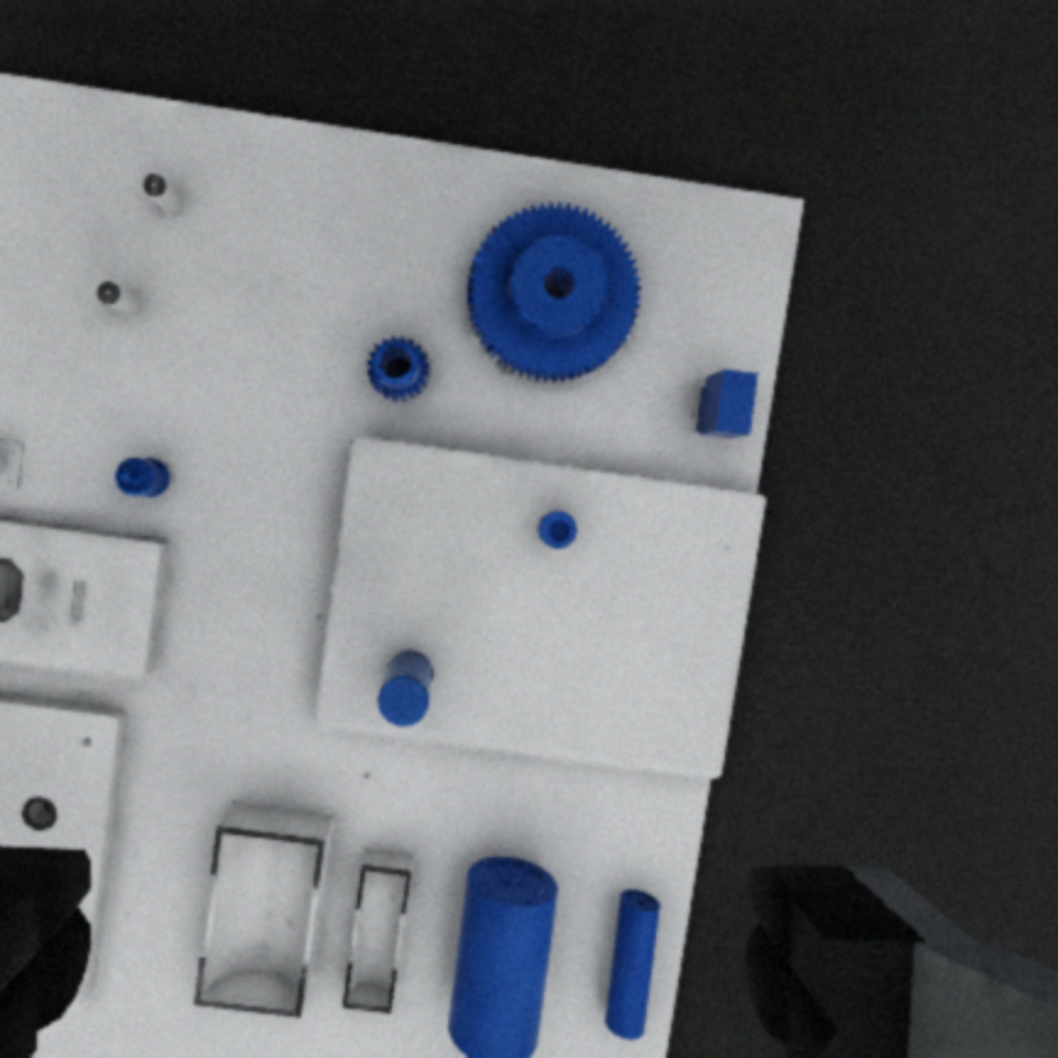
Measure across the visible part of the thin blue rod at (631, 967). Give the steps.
True span: about 5.2 cm
Endpoints: (622, 1038), (641, 891)
Span in the image = sqrt((641 - 622)^2 + (1038 - 891)^2) = 148 px
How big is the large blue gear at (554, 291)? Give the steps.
True span: about 6.1 cm
Endpoints: (554, 208), (554, 381)
Span in the image = 381 - 208 = 173 px
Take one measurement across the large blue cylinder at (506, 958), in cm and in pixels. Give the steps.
True span: about 3.3 cm
Endpoints: (455, 952), (547, 964)
Span in the image = sqrt((547 - 455)^2 + (964 - 952)^2) = 93 px
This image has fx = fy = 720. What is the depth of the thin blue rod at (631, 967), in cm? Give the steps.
Distance = focal length * true span / span in the image = 720 * 5.2 / 148 = 25.3 cm
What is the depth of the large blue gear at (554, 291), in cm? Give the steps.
Distance = focal length * true span / span in the image = 720 * 6.1 / 173 = 25.4 cm
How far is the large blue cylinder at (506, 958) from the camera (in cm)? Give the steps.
Distance = focal length * true span / span in the image = 720 * 3.3 / 93 = 25.5 cm
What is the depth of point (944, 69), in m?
0.275
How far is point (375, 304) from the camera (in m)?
0.266
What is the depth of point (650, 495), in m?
0.258
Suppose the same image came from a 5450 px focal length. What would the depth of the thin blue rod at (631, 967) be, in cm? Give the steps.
Distance = focal length * true span / span in the image = 5450 * 5.2 / 148 = 191.5 cm
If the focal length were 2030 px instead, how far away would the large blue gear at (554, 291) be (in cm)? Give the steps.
Distance = focal length * true span / span in the image = 2030 * 6.1 / 173 = 71.6 cm
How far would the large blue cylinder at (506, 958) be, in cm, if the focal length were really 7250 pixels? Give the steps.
Distance = focal length * true span / span in the image = 7250 * 3.3 / 93 = 257.3 cm
